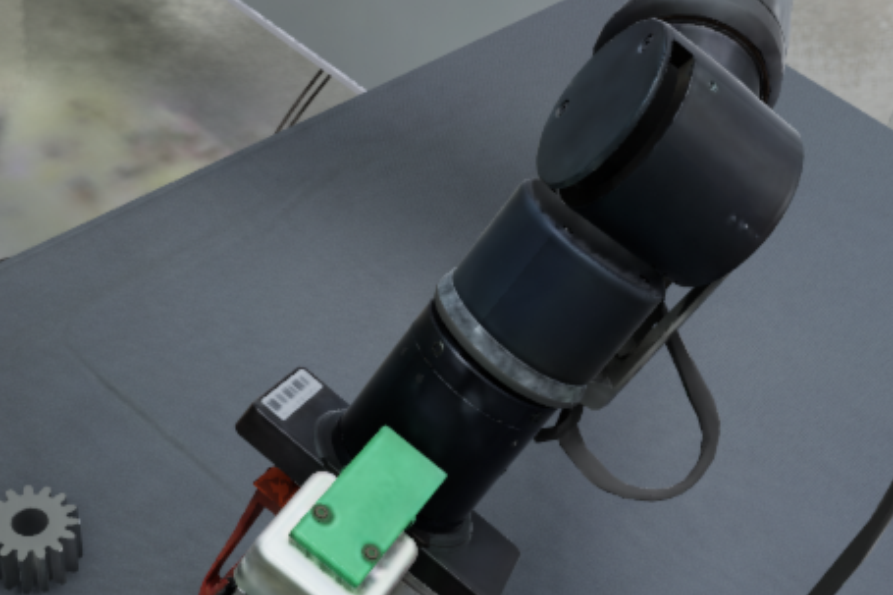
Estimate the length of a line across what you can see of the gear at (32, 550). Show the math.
True size ≈ 4.4 cm
Opposite edges: (23, 490), (39, 588)
Size in pixels = √((39 − 23)² + (588 − 490)²) = 99 px
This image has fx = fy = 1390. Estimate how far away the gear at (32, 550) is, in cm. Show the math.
Depth = focal length × true size ÷ size in pixels = 1390 × 4.4 ÷ 99 = 61.8 cm
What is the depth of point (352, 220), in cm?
82.0
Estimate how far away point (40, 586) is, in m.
0.617
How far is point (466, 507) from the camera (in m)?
0.481
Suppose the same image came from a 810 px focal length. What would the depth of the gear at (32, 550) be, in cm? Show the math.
Depth = focal length × true size ÷ size in pixels = 810 × 4.4 ÷ 99 = 36.0 cm
